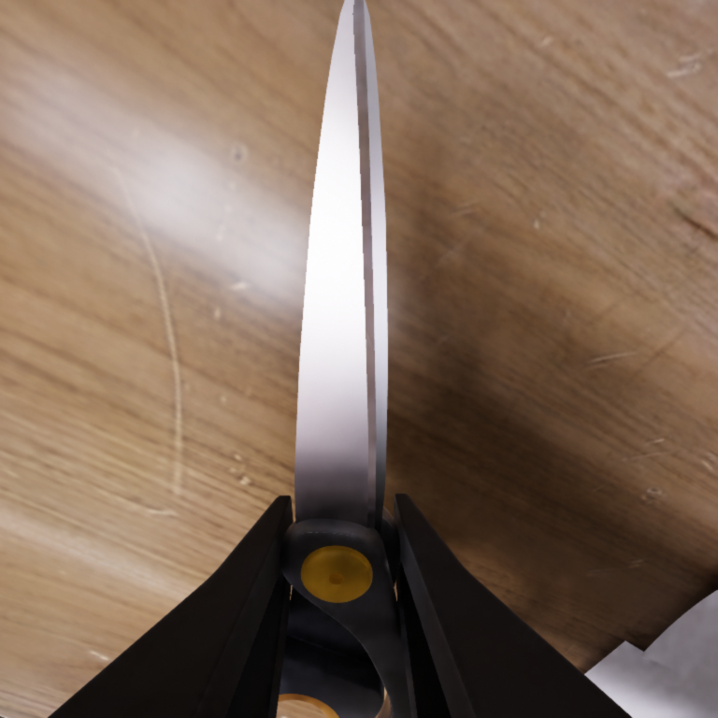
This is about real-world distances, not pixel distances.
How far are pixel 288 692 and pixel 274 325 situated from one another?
0.099 metres

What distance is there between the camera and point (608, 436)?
0.166 meters

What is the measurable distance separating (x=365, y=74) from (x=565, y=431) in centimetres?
14.5

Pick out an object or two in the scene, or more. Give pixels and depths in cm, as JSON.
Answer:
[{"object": "scissors", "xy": [332, 514], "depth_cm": 8.6}]

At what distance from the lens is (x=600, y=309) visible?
14.9 cm

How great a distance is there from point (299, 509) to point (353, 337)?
0.122 ft

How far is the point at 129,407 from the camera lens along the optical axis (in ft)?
0.509

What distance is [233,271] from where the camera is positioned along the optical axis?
14.0 centimetres

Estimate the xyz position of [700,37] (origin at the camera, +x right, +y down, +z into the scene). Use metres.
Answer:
(0.094, -0.089, 0.122)

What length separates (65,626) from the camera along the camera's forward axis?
0.190 meters

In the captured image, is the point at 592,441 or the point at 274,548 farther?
the point at 592,441

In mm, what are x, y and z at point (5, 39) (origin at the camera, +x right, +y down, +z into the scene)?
(-94, -84, 117)

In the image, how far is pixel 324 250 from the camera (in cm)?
6.8

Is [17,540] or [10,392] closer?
[10,392]

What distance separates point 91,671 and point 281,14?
26.6 cm

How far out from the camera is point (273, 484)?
0.168 m

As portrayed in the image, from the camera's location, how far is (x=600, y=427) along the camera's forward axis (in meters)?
0.165

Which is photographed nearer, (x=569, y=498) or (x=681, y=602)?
(x=569, y=498)
